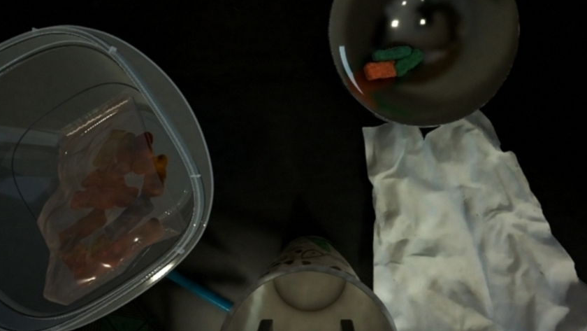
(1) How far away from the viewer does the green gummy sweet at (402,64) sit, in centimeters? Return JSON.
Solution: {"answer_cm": 24.4}
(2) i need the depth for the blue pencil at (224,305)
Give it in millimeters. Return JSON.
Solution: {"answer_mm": 262}
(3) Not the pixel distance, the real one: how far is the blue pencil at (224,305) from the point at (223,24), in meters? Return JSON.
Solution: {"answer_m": 0.231}
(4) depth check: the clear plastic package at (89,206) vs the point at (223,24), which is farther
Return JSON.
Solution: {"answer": "point at (223,24)"}
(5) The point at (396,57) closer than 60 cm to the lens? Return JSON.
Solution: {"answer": true}
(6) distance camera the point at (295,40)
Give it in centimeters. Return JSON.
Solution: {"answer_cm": 25.7}
